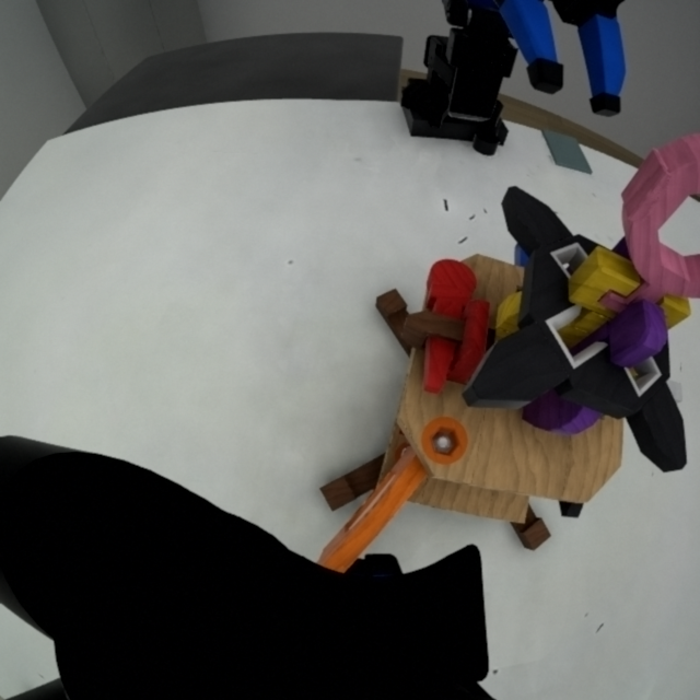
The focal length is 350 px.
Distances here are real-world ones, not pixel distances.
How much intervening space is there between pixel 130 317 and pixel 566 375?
25.8 centimetres

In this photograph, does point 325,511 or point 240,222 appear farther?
point 240,222

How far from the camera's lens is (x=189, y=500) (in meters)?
0.015

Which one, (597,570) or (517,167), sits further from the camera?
(517,167)

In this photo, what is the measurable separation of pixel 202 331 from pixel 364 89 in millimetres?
470

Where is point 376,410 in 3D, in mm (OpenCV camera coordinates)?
(15, 34, 194)

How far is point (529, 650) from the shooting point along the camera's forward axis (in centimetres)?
13.5

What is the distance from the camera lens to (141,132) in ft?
1.036

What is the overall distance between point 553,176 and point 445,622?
383 mm

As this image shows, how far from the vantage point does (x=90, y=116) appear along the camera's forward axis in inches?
18.59

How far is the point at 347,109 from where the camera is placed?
31.2 centimetres

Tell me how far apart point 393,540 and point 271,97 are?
1.889ft

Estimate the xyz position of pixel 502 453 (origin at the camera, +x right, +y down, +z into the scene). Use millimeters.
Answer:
(48, 33, 99)

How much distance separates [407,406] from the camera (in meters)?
0.105

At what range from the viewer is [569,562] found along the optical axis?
156mm

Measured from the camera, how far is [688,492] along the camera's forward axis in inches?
6.43

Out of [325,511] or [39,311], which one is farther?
[39,311]
